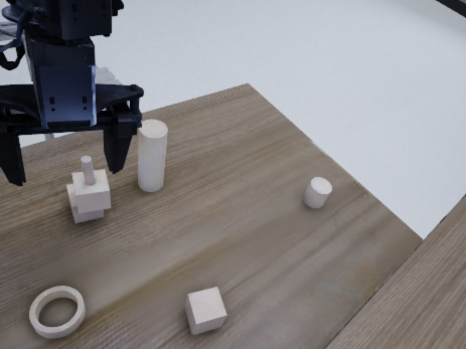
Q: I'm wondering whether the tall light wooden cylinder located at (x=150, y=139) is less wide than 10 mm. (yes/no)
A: no
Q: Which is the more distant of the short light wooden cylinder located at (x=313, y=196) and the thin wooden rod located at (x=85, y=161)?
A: the short light wooden cylinder
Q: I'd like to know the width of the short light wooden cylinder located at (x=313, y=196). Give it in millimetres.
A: roughly 27 mm
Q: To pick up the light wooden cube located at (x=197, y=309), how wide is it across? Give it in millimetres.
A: roughly 36 mm
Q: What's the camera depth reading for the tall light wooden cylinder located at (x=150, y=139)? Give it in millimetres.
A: roughly 378 mm
